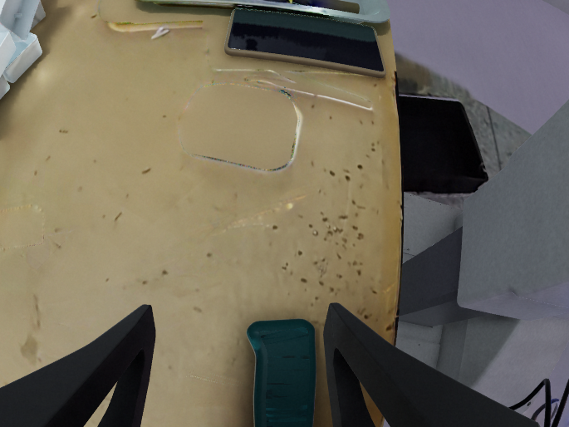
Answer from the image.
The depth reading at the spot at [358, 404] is 0.093 meters.
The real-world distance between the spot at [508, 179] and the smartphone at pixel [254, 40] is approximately 0.344 meters.
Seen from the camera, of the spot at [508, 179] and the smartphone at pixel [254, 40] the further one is the spot at [508, 179].
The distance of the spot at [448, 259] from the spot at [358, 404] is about 0.515 meters.
